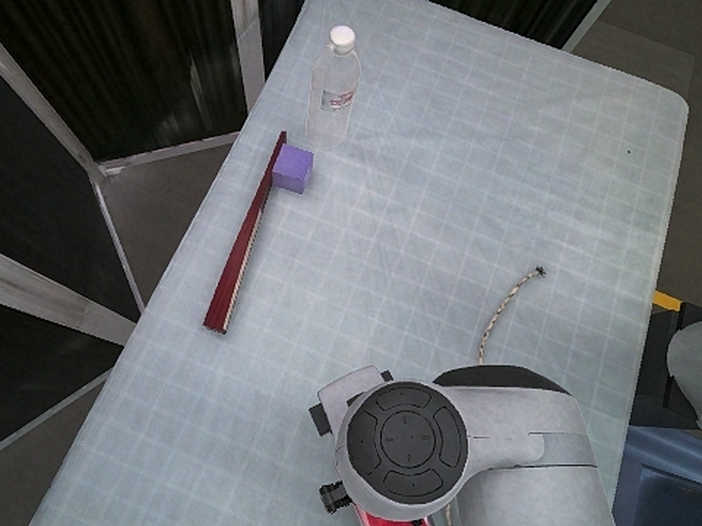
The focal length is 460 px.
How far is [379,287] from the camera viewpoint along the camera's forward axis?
0.704 metres

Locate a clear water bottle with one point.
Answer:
[325, 122]

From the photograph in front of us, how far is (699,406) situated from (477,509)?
57.0 cm

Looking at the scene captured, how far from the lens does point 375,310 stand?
0.693m

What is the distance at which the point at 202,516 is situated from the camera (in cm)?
58.2

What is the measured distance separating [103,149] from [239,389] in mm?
1075

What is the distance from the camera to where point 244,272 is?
0.684 meters

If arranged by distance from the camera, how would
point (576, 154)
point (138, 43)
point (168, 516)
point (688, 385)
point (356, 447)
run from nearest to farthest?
point (356, 447) < point (168, 516) < point (688, 385) < point (576, 154) < point (138, 43)

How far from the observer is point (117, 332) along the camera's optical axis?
1.065 meters

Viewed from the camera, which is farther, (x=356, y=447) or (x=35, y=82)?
(x=35, y=82)

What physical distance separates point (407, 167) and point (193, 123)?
88.4 cm

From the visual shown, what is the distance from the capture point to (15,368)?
85.6 centimetres

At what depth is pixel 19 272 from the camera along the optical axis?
655 mm

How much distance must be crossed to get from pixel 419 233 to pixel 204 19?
2.476 ft

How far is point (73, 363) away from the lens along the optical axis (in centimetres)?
102.5

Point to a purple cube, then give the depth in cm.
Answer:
[293,161], 69.4 cm

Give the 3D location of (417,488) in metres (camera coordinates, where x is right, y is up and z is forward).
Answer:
(0.037, -0.127, 0.260)

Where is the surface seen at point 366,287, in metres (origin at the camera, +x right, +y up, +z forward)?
(0.022, -0.037, 0.702)

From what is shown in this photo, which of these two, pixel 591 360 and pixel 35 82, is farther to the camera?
pixel 35 82

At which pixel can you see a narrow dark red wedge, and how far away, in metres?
(225,288), 0.636 metres
